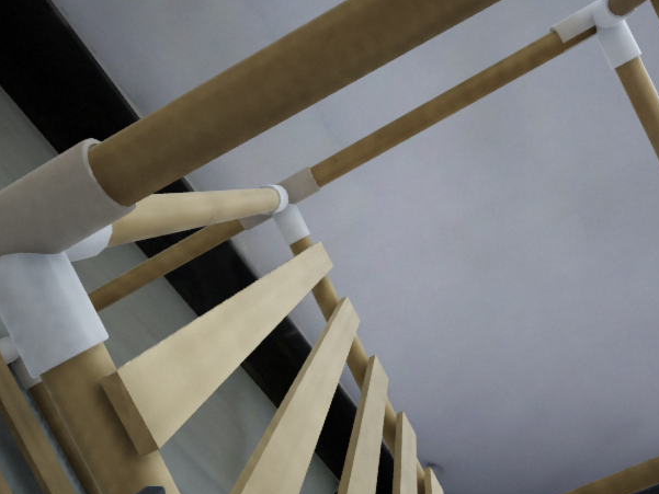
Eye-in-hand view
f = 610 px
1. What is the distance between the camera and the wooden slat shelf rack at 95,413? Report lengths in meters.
approximately 0.157 meters
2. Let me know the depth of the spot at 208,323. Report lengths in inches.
approximately 8.7 inches
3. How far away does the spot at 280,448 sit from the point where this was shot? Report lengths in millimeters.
approximately 229 millimeters
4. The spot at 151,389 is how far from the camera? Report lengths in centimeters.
approximately 16.6 centimeters
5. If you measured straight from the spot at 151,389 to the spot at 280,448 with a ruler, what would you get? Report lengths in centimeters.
approximately 7.9 centimeters
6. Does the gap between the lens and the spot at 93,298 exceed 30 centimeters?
yes
